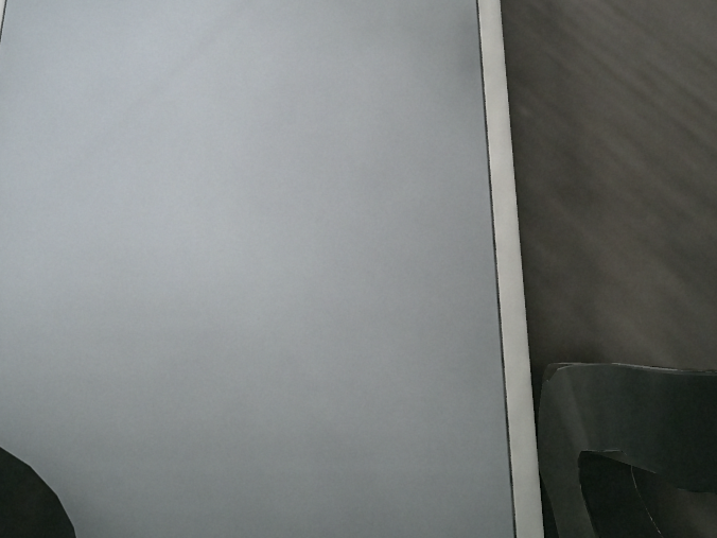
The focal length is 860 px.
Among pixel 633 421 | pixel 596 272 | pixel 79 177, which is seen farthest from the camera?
pixel 596 272

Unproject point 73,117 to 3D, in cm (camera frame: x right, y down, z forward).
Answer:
(-3.6, -1.9, 10.7)

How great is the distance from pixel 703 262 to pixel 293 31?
67mm

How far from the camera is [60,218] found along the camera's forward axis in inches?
4.02

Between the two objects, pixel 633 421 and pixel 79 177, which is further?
pixel 79 177

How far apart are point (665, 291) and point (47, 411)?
85 millimetres

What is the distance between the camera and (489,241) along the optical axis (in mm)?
103

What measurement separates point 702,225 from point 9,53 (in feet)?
0.329

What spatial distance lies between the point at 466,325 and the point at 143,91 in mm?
50

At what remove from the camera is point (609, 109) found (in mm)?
136

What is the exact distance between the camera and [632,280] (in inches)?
4.97

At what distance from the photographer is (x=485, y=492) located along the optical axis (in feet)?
0.305

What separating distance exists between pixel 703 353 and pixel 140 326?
0.077m

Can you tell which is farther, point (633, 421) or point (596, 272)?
point (596, 272)

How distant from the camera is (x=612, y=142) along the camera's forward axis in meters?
0.134

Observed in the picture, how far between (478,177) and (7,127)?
0.059 meters

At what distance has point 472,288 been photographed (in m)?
0.101

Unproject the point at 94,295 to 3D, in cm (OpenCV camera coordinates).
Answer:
(-3.1, 0.3, 9.9)

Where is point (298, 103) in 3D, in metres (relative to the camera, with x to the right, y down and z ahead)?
(-0.008, -0.021, 0.108)

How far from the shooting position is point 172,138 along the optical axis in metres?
0.106

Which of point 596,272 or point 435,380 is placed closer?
point 435,380

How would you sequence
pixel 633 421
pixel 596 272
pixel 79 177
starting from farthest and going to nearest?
pixel 596 272
pixel 79 177
pixel 633 421

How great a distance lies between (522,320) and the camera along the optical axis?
100mm
